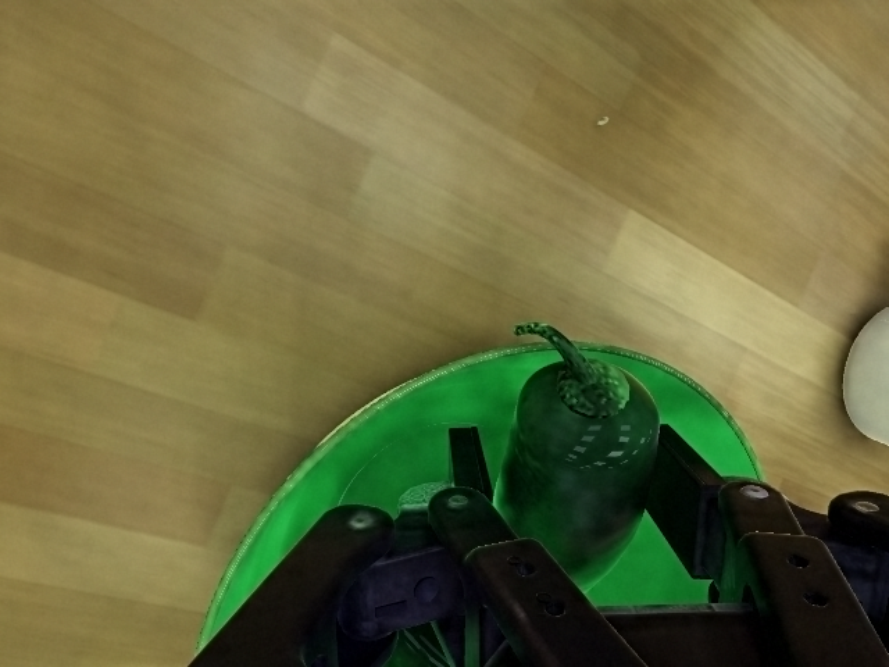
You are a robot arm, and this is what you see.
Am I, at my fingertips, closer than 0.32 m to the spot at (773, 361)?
Yes

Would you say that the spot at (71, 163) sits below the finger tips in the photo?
No.

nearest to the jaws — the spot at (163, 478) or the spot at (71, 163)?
The spot at (163, 478) is the closer one.

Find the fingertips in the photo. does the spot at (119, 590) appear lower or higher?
The spot at (119, 590) is lower in the photo.

